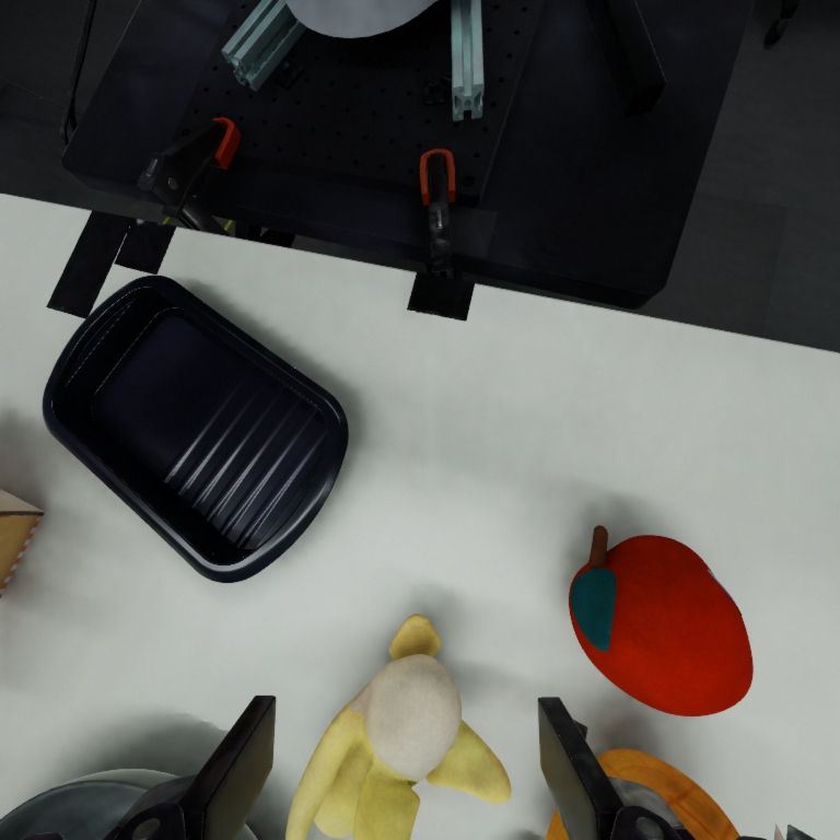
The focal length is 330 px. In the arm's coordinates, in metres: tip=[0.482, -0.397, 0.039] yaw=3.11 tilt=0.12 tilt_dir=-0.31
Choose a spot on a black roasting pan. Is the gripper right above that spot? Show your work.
Black roasting pan: at (235, 405)
Where the gripper would land: (433, 589)
Gap right in the picture ≈ -0.164 m
Gap up in the picture ≈ 0.137 m
Picture right, in the arm's axes = (cos(yaw), sin(yaw)) = (cos(3.11), sin(3.11)) = (-1.000, 0.032)
Picture up, in the arm's axes = (-sin(yaw), cos(yaw)) = (-0.032, -1.000)
Move = gap right × picture right + gap up × picture up = -0.164 × (-1.000, 0.032) + 0.137 × (-0.032, -1.000) = (0.160, -0.142) m
Goal = tip + move = (0.482, -0.397) + (0.160, -0.142) = (0.642, -0.539) m
Distance to move = √(0.160² + (-0.142)²) = 0.214 m
Lined up (within 0.02 m)? 0.214 ≥ 0.02, so no
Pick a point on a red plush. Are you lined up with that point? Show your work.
Red plush: at (678, 631)
Where the gripper would land: (433, 589)
Gap right in the picture ≈ 0.114 m
Gap up in the picture ≈ 0.014 m (measured parallel to the ground, though from here the point appears below the landing spot)
Picture right, in the arm's axes = (cos(yaw), sin(yaw)) = (cos(3.11), sin(3.11)) = (-1.000, 0.032)
Picture up, in the arm's axes = (-sin(yaw), cos(yaw)) = (-0.032, -1.000)
Move = gap right × picture right + gap up × picture up = 0.114 × (-1.000, 0.032) + 0.014 × (-0.032, -1.000) = (-0.114, -0.010) m
Goal = tip + move = (0.482, -0.397) + (-0.114, -0.010) = (0.368, -0.407) m
Distance to move = √((-0.114)² + (-0.010)²) = 0.114 m
Lined up (within 0.02 m)? 0.114 ≥ 0.02, so no
